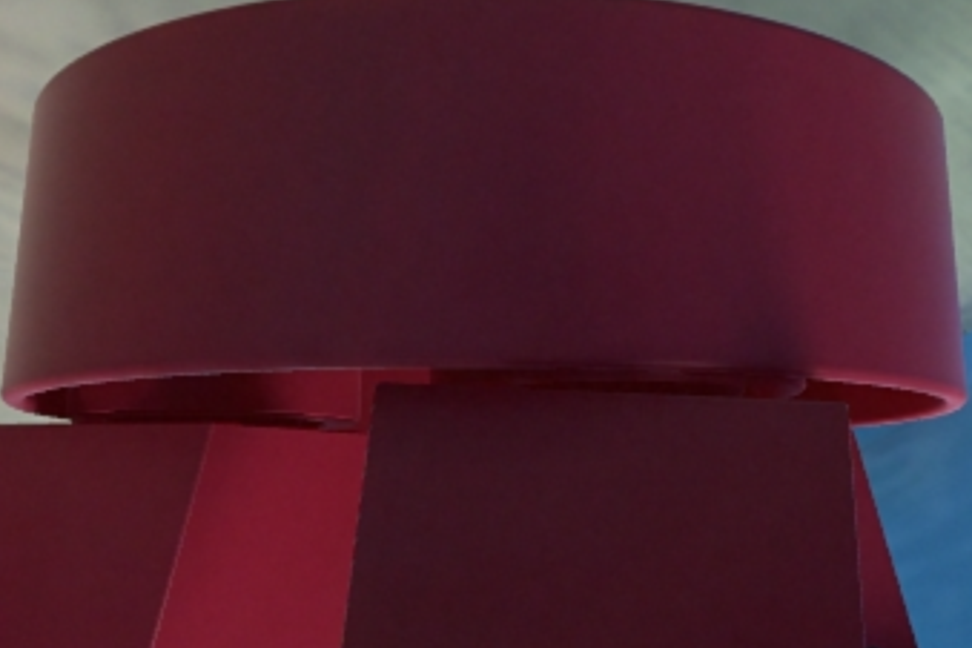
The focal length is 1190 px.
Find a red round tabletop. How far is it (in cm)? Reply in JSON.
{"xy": [632, 182], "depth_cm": 9.0}
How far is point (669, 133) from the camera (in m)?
0.091
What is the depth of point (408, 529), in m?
0.083
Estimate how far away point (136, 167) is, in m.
0.096
